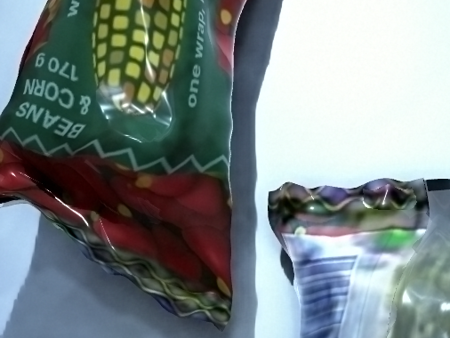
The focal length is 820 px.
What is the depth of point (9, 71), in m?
0.247
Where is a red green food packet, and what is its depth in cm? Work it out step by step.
Location: (152, 186)
Opposite edges: (5, 106), (232, 128)
Span in the image = √((232 - 5)² + (128 - 106)²) = 228 px
True span ≈ 5.4 cm
Distance = focal length · true span / span in the image = 820 · 5.4 / 228 = 19.4 cm
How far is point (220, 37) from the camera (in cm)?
20.6
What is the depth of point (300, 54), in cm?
23.0
